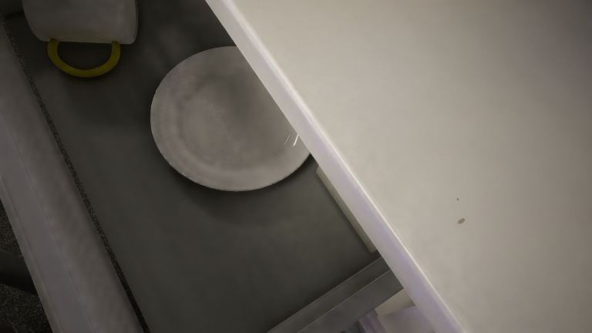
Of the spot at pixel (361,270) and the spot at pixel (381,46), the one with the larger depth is the spot at pixel (361,270).
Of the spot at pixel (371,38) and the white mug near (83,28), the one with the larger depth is the white mug near (83,28).
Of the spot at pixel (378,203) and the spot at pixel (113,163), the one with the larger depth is the spot at pixel (113,163).
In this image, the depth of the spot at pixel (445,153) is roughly 26.7 cm.
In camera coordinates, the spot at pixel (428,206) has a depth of 25.0 cm.
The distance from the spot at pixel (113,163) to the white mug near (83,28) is 15.2 cm.
